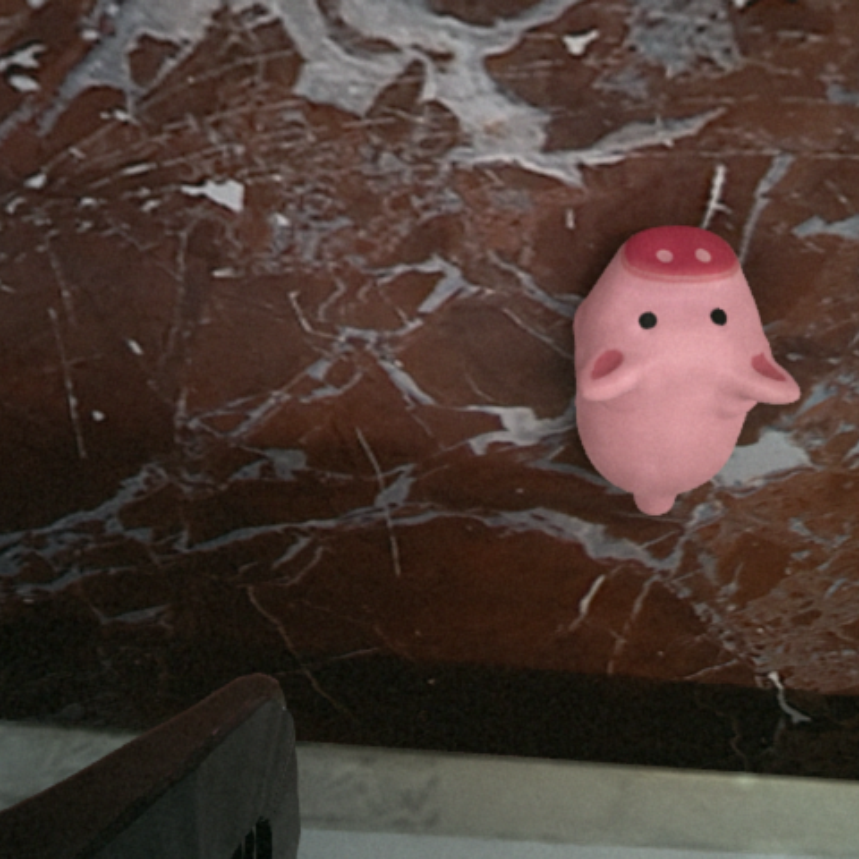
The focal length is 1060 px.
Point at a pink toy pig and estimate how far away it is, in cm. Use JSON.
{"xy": [693, 308], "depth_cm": 16.8}
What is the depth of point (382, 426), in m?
0.206
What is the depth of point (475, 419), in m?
0.207
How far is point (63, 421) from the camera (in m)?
0.200
